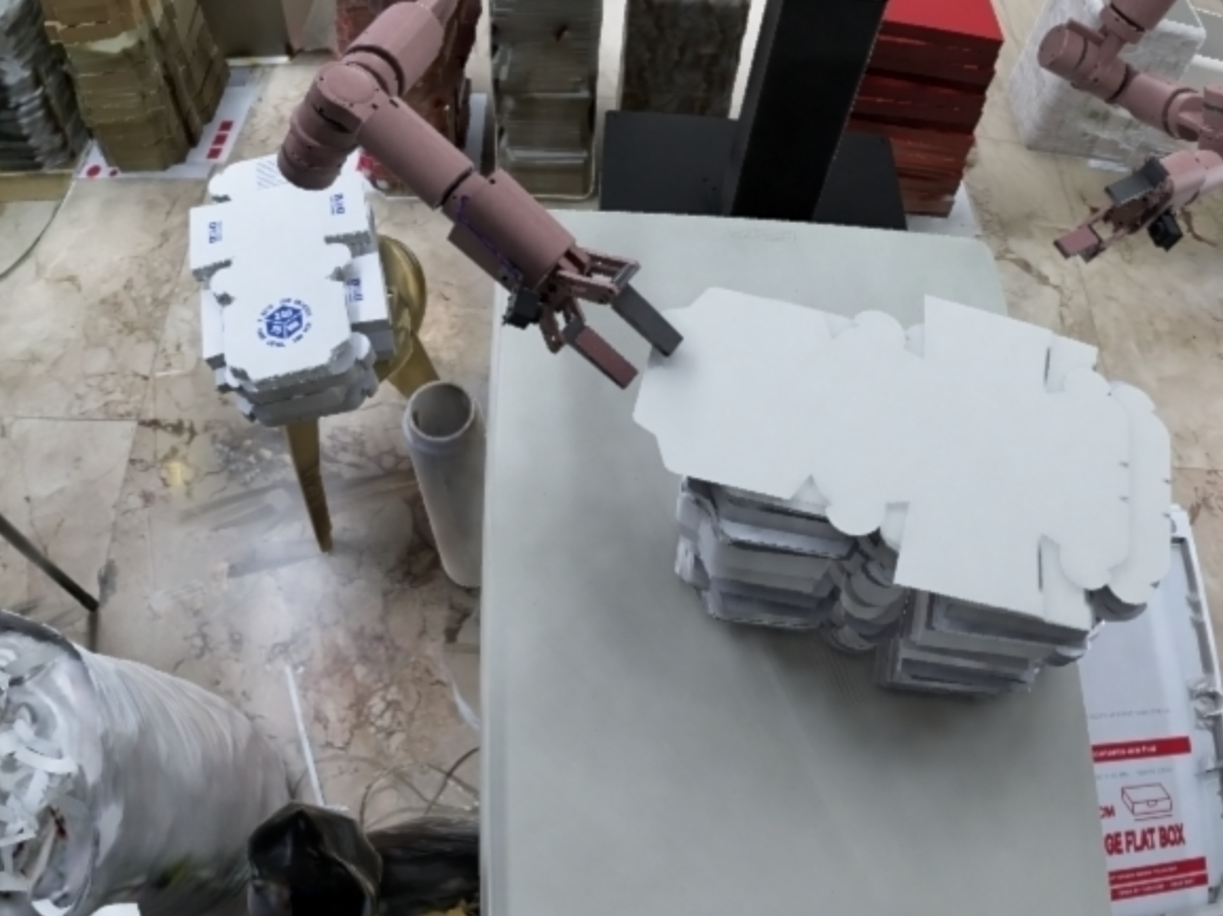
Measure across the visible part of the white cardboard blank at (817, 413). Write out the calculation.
Real span ≈ 39.6 cm
Edge pixels: (645, 366), (1127, 498)
Span in the image = √((1127 - 645)² + (498 - 366)²) = 500 px
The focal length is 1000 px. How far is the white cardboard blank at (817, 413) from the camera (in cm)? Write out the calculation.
Depth = focal length · real span / span in the image = 1000 · 39.6 / 500 = 79.2 cm
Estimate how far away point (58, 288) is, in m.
1.825
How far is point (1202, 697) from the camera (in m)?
1.442
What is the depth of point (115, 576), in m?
1.601
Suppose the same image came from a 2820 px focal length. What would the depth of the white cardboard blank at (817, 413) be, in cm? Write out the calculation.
Depth = focal length · real span / span in the image = 2820 · 39.6 / 500 = 223.3 cm
